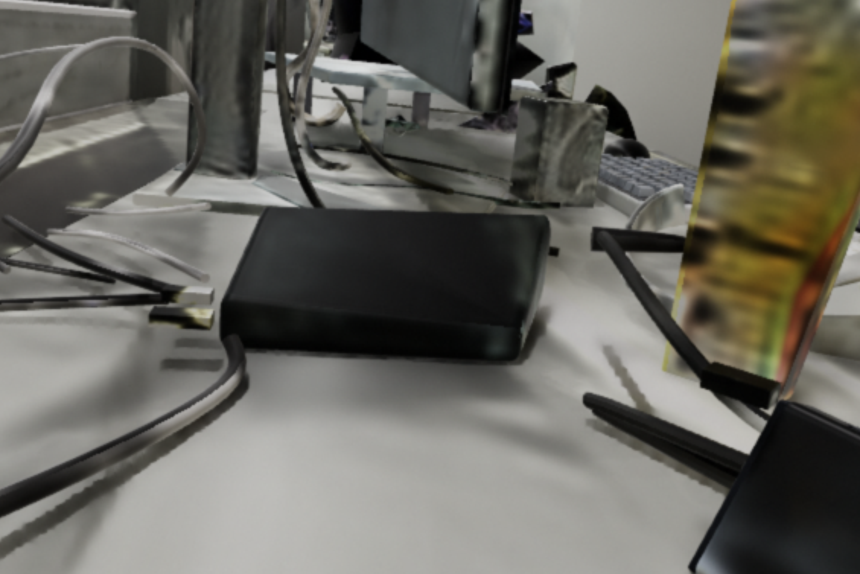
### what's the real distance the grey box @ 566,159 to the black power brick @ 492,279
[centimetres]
36.0cm

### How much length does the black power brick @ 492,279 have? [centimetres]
12.7cm

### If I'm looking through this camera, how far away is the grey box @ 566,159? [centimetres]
68.5cm

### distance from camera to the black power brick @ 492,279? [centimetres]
34.6cm

